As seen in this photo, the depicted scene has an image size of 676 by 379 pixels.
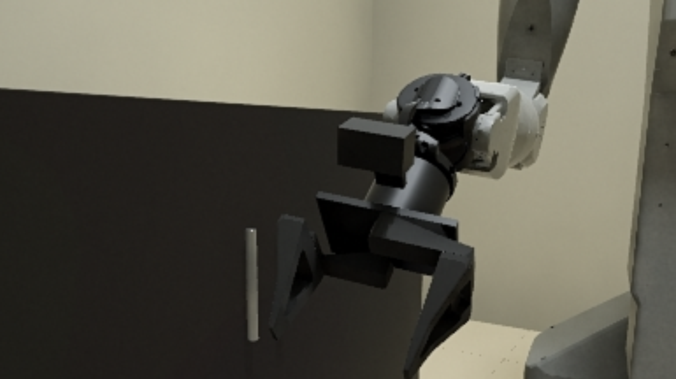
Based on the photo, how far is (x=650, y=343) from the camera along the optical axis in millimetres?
767

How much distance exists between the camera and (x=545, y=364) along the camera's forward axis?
0.995m

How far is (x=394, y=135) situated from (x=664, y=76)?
1.743 feet

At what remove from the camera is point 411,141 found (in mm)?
367

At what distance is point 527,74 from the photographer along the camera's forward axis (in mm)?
892

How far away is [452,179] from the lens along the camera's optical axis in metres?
0.456

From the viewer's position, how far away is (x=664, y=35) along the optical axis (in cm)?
69.6

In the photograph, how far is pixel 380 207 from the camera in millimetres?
415

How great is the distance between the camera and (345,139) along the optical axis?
1.212 ft

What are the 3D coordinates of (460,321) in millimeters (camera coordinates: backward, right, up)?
(-406, 86, -91)

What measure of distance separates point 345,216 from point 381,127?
3.51 inches

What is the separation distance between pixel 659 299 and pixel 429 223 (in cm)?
52.4

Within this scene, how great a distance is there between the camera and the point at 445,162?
451 mm

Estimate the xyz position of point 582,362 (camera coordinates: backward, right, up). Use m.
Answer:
(-0.974, 0.414, -0.290)

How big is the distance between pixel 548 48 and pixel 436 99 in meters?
0.473

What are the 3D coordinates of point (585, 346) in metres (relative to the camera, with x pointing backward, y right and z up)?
(-0.979, 0.422, -0.265)
